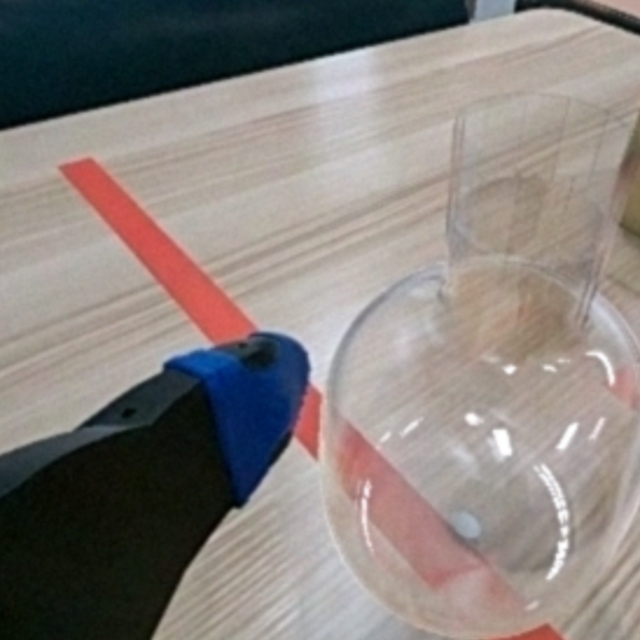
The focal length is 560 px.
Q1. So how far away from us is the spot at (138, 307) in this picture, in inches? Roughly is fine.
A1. The camera is separated from the spot at (138, 307) by 11 in.

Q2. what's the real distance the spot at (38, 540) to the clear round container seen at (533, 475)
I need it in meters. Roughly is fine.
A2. From the spot at (38, 540) to the clear round container seen at (533, 475) it is 0.08 m.

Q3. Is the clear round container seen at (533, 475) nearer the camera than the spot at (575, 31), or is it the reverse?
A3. Comparing the clear round container seen at (533, 475) and the spot at (575, 31), the smaller distance from the camera belongs to the clear round container seen at (533, 475).

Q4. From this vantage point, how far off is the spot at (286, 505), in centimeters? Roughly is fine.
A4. Looking through the camera, the spot at (286, 505) is about 20 cm away.

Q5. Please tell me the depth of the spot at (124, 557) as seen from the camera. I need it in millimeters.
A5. The spot at (124, 557) has a depth from the camera of 85 mm.

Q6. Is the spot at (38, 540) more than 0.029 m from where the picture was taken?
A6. Yep.

